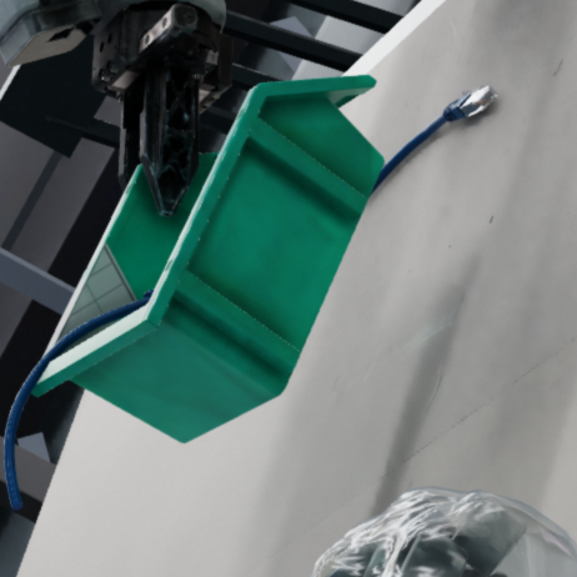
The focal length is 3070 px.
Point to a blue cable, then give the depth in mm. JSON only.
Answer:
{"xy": [74, 336], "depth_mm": 1439}

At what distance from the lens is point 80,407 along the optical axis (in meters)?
2.011

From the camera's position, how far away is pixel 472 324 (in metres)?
1.428

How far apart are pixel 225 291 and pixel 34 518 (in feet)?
5.483

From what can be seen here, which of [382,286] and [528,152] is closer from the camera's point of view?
[528,152]

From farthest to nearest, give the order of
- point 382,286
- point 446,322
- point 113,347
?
point 382,286, point 446,322, point 113,347

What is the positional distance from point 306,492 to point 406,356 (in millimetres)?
89

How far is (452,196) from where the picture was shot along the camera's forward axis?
1546 millimetres

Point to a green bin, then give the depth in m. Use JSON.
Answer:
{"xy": [291, 245], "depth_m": 1.403}

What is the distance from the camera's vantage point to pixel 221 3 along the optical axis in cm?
152.8

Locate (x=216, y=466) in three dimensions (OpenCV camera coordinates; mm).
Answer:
(-39, 97, 1677)

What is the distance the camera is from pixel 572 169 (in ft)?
4.632

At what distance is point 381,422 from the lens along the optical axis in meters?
1.473

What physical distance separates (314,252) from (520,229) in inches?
3.96

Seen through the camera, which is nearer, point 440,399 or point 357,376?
point 440,399

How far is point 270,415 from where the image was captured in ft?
5.368

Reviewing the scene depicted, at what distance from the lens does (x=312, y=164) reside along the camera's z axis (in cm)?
141.2

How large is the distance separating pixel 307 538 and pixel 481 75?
27.7 centimetres

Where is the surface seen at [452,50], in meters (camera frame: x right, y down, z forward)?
(0.089, -0.130, 1.670)
